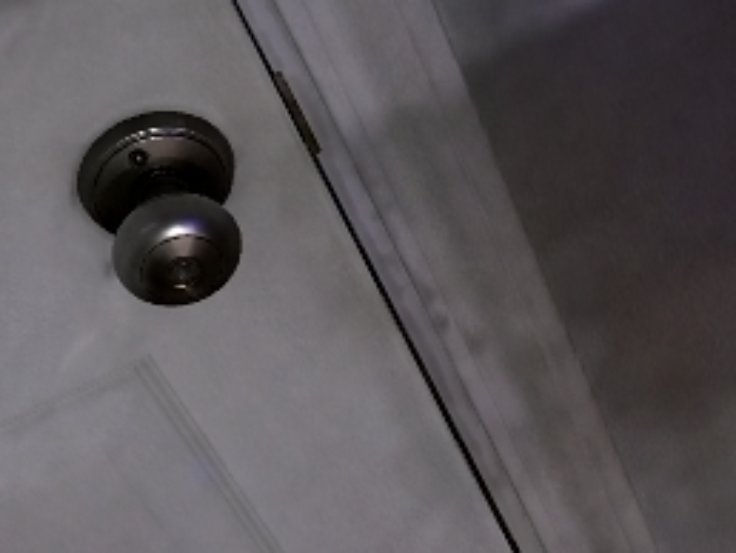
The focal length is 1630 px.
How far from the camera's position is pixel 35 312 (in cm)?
71.3

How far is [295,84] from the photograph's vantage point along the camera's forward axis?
66.7 cm

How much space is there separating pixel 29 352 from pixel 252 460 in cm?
14.1

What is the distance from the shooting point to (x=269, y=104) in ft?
2.21

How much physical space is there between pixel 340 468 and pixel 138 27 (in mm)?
295

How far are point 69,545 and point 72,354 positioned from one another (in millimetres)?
135

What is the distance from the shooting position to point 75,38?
0.63m

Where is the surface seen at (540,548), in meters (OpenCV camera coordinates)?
(0.095, 0.151, 0.925)

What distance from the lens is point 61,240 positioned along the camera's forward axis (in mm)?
691

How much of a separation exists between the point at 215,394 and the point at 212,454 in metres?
0.04

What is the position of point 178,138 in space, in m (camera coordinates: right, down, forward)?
(-0.078, -0.057, 0.660)

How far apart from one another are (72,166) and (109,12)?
0.07m

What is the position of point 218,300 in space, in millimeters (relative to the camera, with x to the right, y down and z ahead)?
(-68, 11, 738)

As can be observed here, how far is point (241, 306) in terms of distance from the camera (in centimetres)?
74.4

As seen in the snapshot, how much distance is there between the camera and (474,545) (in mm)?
909

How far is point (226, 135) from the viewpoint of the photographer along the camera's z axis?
67.7 centimetres

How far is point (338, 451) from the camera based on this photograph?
828 millimetres
